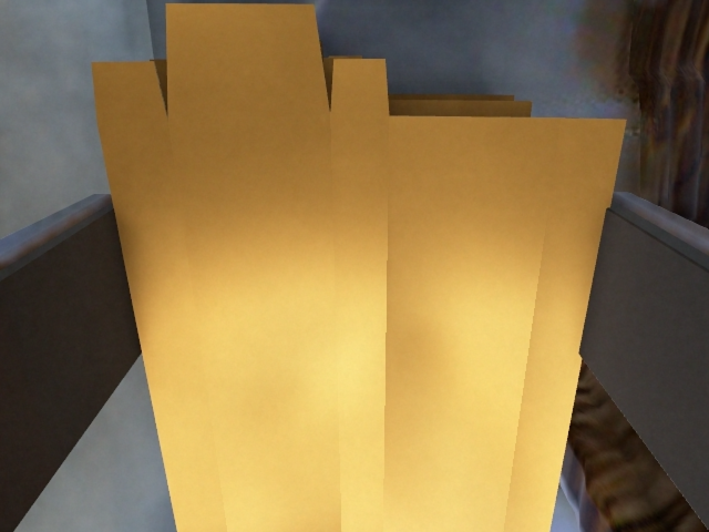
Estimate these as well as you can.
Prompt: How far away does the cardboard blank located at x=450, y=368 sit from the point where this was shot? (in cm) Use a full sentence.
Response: The camera is separated from the cardboard blank located at x=450, y=368 by 10.2 cm.

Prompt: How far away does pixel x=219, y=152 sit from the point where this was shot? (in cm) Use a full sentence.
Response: The camera is separated from pixel x=219, y=152 by 8.5 cm.

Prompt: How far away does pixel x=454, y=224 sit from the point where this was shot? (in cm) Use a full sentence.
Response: The camera is separated from pixel x=454, y=224 by 9.1 cm.

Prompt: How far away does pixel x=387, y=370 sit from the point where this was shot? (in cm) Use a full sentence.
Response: The camera is separated from pixel x=387, y=370 by 10.5 cm.

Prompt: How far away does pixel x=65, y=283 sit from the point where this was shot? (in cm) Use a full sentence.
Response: The camera is separated from pixel x=65, y=283 by 7.1 cm.

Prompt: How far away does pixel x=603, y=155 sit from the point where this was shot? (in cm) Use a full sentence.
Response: The camera is separated from pixel x=603, y=155 by 8.1 cm.

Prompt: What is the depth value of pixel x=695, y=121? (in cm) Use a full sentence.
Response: Looking through the camera, pixel x=695, y=121 is about 12.1 cm away.

